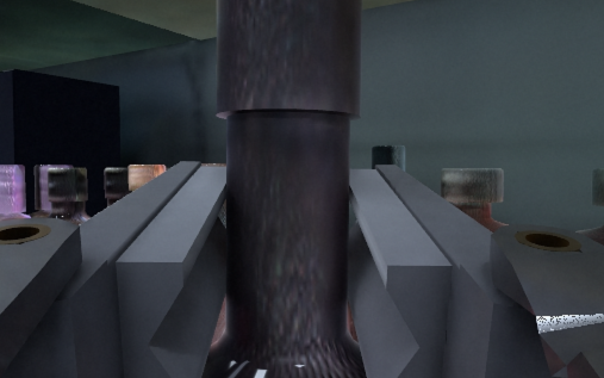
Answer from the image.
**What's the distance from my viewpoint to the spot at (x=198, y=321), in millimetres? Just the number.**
76

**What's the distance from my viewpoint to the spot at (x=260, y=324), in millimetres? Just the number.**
89

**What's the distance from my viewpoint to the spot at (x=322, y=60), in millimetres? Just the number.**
85

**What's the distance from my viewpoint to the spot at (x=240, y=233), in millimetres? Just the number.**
91

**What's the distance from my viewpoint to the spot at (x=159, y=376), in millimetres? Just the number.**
61

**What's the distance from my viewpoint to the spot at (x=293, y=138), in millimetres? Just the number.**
87

